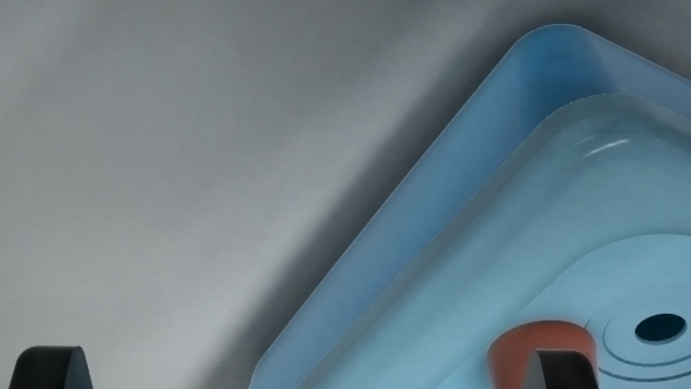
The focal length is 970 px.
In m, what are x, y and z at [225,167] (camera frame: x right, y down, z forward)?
(-0.044, -0.010, 0.355)

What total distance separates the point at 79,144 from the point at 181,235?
0.06m

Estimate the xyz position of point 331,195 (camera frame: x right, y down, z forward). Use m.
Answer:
(-0.005, 0.000, 0.366)

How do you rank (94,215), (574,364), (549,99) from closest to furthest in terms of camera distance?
(574,364) < (549,99) < (94,215)

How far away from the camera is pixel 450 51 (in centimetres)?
32.3

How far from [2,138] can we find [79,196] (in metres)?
0.04

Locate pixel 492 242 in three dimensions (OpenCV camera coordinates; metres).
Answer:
(0.037, 0.012, 0.245)

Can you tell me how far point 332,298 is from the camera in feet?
1.19

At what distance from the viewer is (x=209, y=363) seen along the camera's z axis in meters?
0.43

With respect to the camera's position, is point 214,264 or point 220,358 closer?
point 214,264

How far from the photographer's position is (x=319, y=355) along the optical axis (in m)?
0.34

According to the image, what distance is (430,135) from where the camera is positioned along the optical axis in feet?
1.14

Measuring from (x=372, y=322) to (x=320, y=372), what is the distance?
31 millimetres

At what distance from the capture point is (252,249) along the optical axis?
385mm

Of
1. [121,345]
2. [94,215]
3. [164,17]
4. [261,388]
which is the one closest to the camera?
[164,17]

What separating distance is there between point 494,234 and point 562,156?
0.092 ft

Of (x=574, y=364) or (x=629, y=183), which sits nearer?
(x=574, y=364)

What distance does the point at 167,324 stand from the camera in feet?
1.36

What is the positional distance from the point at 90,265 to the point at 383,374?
0.16 metres

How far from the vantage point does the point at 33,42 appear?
0.32m

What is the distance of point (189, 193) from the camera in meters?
0.36

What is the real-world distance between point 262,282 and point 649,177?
0.20 m

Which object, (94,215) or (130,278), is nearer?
(94,215)
